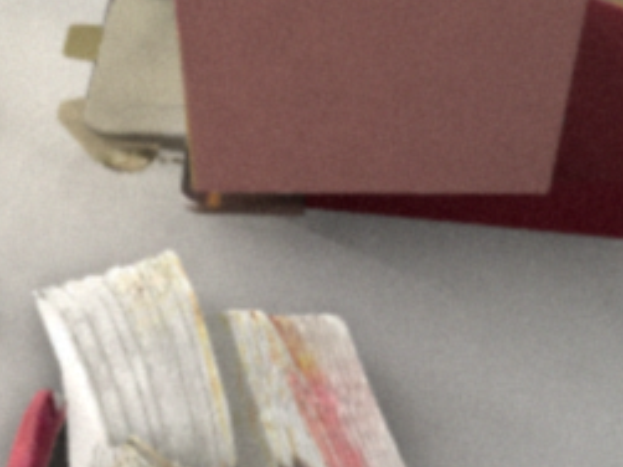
Is point [589, 440] at less than 50 centimetres from the camera? Return a boolean. True
Is point [33, 391] at less than 80 centimetres from the camera? Return a boolean. True
Is point [601, 58] at less than 69 centimetres from the camera? Return a boolean. True
Is point [380, 13] at less than 89 centimetres from the camera? Return a boolean. True
Is point [16, 239] at less than 30 centimetres from the camera? Return a boolean. False
Is point [259, 373] at less than 20 centimetres from the camera? Return a boolean. False
What's the camera depth reading for point [594, 185]? Report lengths in centimetres. Number only. 42.8
